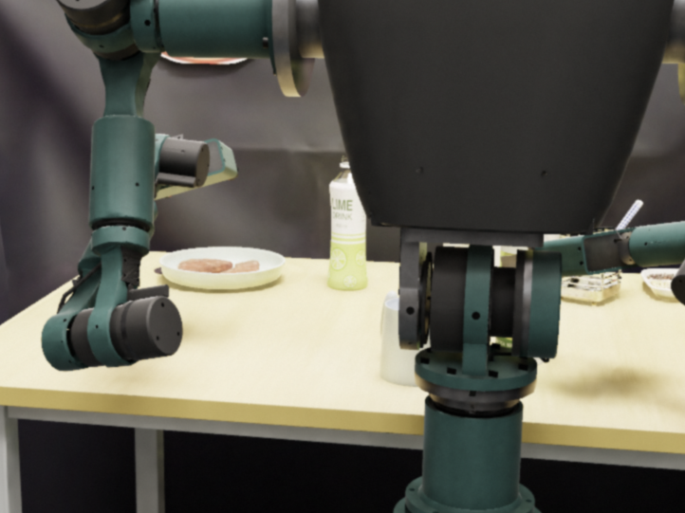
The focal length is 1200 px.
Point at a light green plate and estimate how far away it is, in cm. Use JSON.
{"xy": [273, 268], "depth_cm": 192.4}
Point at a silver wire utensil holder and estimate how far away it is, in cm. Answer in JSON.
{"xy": [596, 286], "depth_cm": 181.9}
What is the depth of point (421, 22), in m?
1.082
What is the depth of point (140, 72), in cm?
126.1
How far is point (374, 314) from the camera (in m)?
1.777
